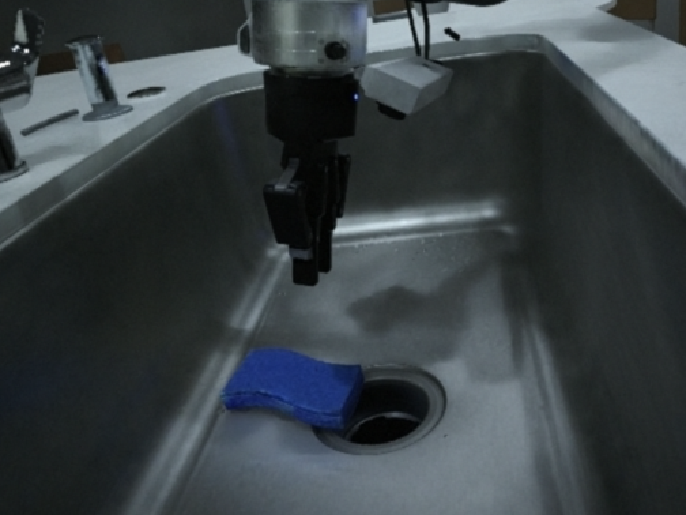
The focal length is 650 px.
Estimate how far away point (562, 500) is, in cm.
43.7
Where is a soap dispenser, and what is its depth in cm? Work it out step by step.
Position in the image: (94, 60)
Edges: (83, 35), (99, 101)
Apparent size = √((99 − 83)² + (101 − 35)²) = 68 px
Physical size ≈ 6.7 cm
Distance = focal length × physical size / apparent size = 650 × 6.7 / 68 = 64.0 cm
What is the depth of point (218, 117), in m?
0.813
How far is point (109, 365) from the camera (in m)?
0.512
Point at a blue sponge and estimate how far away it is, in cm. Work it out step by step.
Position in the image: (304, 380)
Edges: (232, 374), (359, 398)
Apparent size = √((359 − 232)² + (398 − 374)²) = 129 px
Physical size ≈ 11.8 cm
Distance = focal length × physical size / apparent size = 650 × 11.8 / 129 = 59.5 cm
